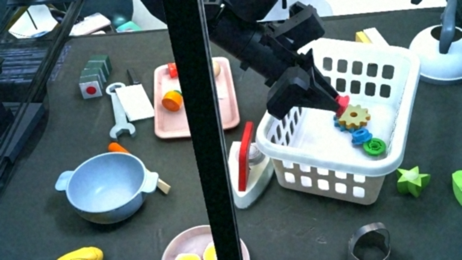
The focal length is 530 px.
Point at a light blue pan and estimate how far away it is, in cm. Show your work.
Location: (94, 182)
Edges: (77, 213), (134, 156)
Apparent span = √((134 - 77)² + (213 - 156)²) = 81 px
Real span ≈ 12.1 cm
Depth = focal length × real span / apparent span = 530 × 12.1 / 81 = 79.2 cm
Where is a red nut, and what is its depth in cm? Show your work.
Location: (343, 106)
Edges: (338, 117), (342, 96)
Apparent span = √((342 - 338)² + (117 - 96)²) = 21 px
Real span ≈ 2.9 cm
Depth = focal length × real span / apparent span = 530 × 2.9 / 21 = 73.2 cm
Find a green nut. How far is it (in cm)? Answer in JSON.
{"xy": [376, 145], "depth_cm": 83.7}
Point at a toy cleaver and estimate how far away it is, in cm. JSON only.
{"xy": [136, 111], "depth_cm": 97.2}
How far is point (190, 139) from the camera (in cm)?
91.6
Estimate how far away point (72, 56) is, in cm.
114.6
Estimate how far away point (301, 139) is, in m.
0.880
